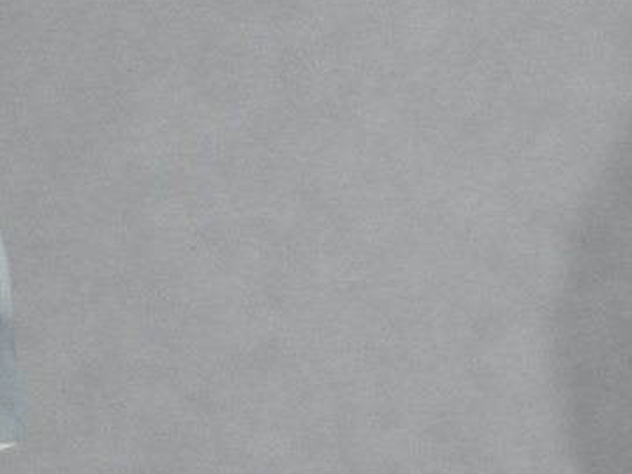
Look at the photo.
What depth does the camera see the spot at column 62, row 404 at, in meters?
1.051 meters

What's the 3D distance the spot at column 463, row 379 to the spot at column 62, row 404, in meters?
0.326 meters

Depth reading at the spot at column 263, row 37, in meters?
0.929 meters

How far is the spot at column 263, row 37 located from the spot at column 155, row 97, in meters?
0.093 meters

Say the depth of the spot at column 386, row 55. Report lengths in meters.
0.925 meters

